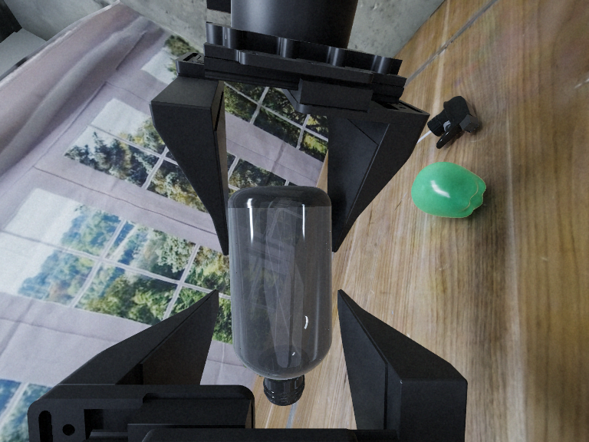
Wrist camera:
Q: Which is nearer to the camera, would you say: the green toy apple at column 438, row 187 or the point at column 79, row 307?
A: The green toy apple at column 438, row 187.
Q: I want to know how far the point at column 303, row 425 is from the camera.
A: The point at column 303, row 425 sits about 0.409 m away.
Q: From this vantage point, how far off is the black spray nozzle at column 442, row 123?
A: It's roughly 0.380 m from the lens.
